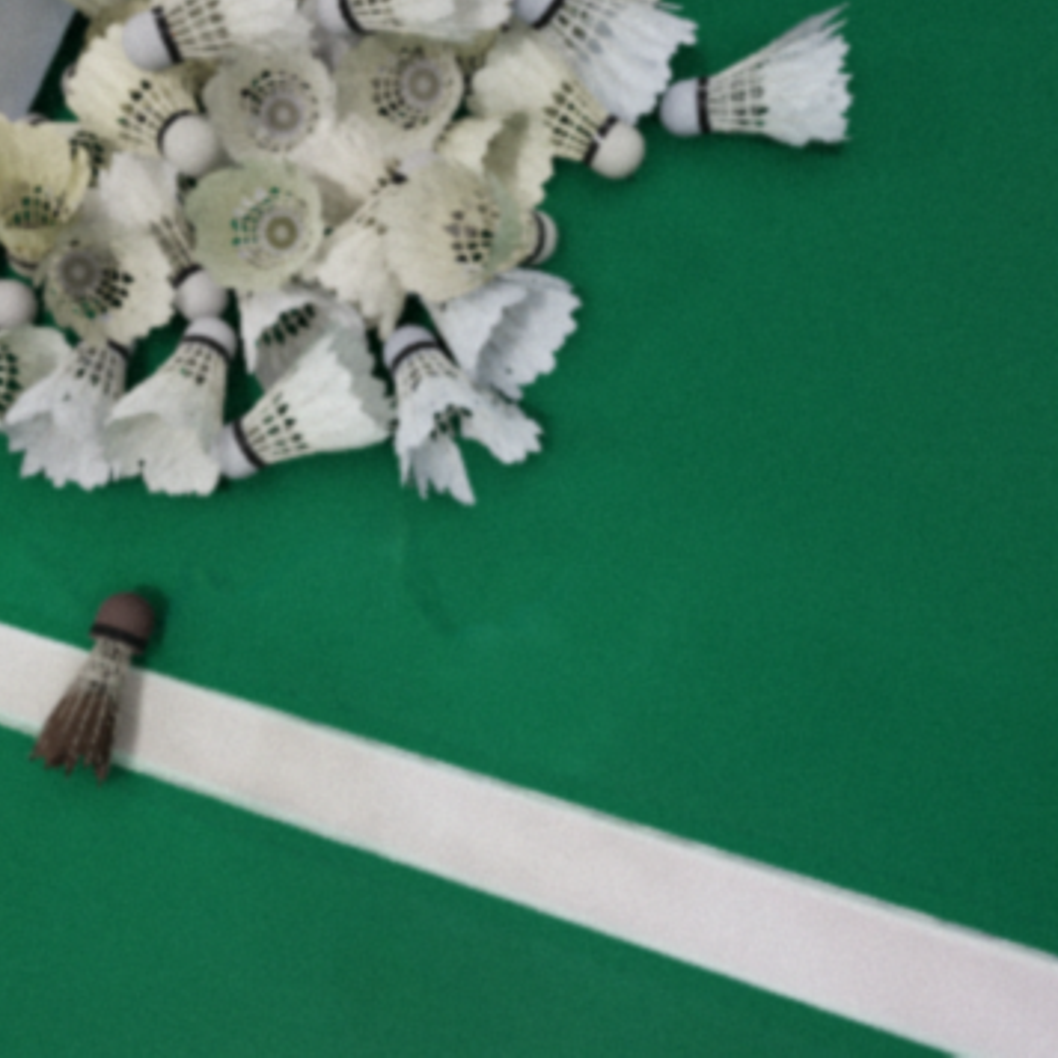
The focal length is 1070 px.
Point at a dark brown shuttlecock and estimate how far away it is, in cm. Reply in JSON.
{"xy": [129, 637], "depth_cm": 47.5}
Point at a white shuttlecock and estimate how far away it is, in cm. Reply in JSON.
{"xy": [803, 96], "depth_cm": 47.4}
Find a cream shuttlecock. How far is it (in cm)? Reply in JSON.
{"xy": [191, 144], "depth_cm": 48.7}
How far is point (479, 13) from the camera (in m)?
0.477
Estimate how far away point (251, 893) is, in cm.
44.9
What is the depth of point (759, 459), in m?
0.468
